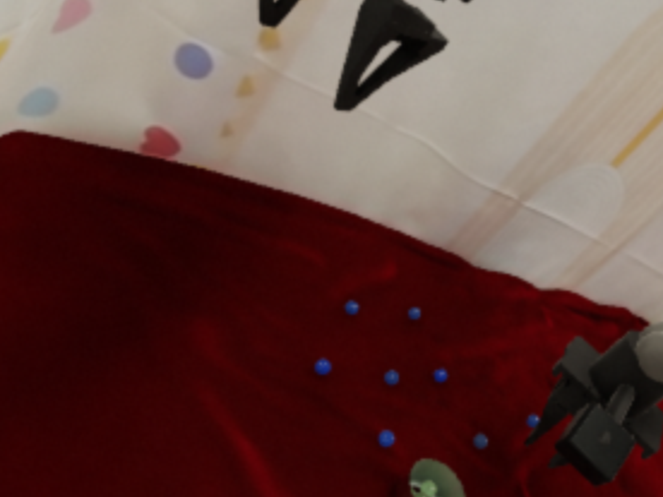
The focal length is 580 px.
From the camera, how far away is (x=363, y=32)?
33.9 cm

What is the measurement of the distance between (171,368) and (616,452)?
329mm

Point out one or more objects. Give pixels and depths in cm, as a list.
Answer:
- small tin (443,476): 45.9 cm

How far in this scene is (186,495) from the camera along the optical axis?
38.6cm

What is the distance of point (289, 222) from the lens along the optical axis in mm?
631

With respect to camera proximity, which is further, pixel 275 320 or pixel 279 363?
pixel 275 320

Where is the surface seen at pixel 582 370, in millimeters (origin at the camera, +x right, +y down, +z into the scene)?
(207, 101, 444)

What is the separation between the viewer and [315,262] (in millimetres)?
621

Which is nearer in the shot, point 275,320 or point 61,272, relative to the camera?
point 61,272

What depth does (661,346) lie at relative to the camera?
1.289 ft

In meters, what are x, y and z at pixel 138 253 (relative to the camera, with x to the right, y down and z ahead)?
(-0.160, 0.007, 0.526)

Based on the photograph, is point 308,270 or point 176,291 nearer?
point 176,291

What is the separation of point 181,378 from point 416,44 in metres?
0.291

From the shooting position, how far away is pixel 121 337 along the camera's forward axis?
1.495 feet

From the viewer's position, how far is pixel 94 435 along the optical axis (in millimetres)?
391

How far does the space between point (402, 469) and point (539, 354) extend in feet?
1.038

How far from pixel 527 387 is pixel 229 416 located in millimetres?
365

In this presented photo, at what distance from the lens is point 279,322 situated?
1.771ft
